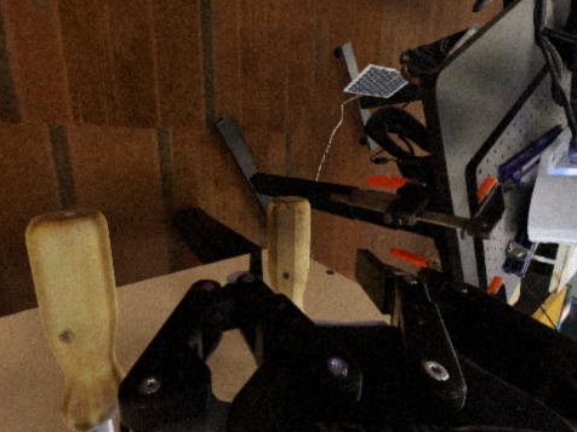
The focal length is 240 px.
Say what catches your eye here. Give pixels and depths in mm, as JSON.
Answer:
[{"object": "foosball rod", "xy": [78, 328], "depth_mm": 111}, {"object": "clamp", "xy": [404, 209], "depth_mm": 413}]

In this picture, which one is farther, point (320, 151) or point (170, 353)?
point (320, 151)

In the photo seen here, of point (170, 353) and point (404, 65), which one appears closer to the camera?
point (170, 353)

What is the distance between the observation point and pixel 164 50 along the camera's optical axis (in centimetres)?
73.7

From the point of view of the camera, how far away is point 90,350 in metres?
0.119

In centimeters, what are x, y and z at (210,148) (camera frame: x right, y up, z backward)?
(-33.9, 29.0, -93.2)

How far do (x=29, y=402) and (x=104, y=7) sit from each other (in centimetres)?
98.1

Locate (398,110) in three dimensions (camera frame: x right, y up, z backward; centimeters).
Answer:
(20.6, 21.6, -50.4)

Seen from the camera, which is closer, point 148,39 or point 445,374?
point 445,374

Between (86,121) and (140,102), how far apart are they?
180 millimetres

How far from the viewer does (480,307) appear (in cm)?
11.3

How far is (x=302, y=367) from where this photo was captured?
0.074 meters

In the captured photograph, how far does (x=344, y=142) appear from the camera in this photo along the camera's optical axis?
1.435 meters

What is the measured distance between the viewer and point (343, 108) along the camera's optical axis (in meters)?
1.366

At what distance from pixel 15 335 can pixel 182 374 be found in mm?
359

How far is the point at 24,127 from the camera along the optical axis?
559 mm

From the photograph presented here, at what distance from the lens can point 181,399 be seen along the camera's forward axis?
0.202 feet

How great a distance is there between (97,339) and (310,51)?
1.359 m
